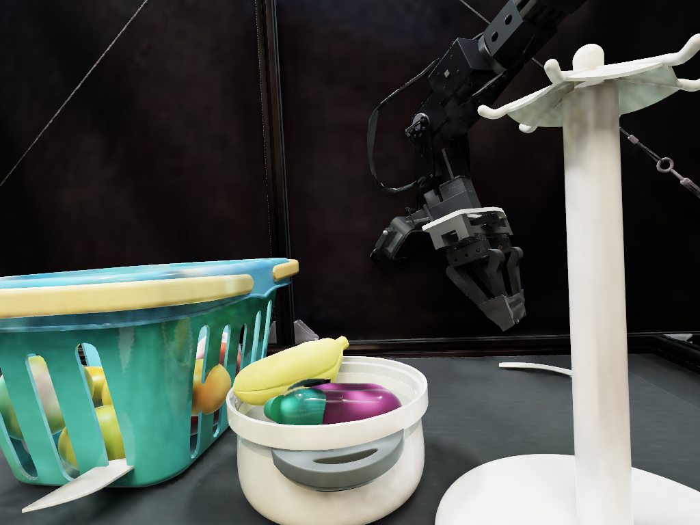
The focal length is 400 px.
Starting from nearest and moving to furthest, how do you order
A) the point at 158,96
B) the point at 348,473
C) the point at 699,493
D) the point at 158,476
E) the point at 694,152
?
the point at 348,473 → the point at 699,493 → the point at 158,476 → the point at 694,152 → the point at 158,96

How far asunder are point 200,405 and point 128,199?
1.309 ft

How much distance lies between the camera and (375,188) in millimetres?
507

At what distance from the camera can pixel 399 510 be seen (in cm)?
21.0

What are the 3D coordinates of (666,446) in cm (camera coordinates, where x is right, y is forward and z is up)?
(20.1, 25.6, -11.7)

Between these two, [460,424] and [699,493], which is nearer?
[699,493]

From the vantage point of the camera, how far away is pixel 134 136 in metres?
0.545

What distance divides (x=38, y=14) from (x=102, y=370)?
53.7 centimetres

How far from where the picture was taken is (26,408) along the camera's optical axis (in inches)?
9.03

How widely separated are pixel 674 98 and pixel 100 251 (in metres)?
0.743

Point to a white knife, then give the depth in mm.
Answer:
(97, 480), 217 mm

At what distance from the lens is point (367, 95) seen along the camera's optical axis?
0.503 m

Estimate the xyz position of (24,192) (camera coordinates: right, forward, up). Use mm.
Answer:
(-461, 570, 99)

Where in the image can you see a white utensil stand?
(590, 89)

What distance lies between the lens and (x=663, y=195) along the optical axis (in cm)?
46.5

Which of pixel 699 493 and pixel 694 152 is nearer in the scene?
pixel 699 493

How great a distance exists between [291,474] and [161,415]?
0.329 feet

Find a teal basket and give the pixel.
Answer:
(140, 339)

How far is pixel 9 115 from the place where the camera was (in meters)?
0.567

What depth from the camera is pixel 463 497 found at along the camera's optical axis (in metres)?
0.198
